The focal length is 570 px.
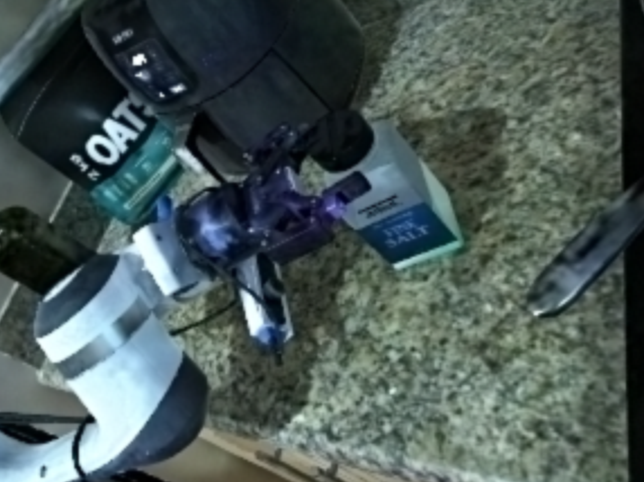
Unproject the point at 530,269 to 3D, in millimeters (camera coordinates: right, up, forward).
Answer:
(170, -18, 545)

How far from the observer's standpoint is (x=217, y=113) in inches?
27.25

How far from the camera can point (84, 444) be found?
51.1 cm

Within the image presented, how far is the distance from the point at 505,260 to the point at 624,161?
12.8 cm

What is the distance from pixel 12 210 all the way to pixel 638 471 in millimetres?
684

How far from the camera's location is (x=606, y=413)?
46.6 cm

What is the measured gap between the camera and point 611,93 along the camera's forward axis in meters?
0.589

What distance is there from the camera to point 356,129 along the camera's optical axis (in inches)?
19.38

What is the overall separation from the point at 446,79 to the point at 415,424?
0.402 m

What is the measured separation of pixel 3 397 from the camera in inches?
33.42

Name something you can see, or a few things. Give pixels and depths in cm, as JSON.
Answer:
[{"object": "dark green glass bottle", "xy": [19, 242], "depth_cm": 67.7}, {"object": "black air fryer", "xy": [165, 32], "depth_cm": 59.7}]

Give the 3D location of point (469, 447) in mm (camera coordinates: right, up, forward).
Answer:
(105, -154, 500)

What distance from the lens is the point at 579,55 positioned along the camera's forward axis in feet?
2.066

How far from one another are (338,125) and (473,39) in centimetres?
31.1

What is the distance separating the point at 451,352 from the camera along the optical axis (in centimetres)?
54.5
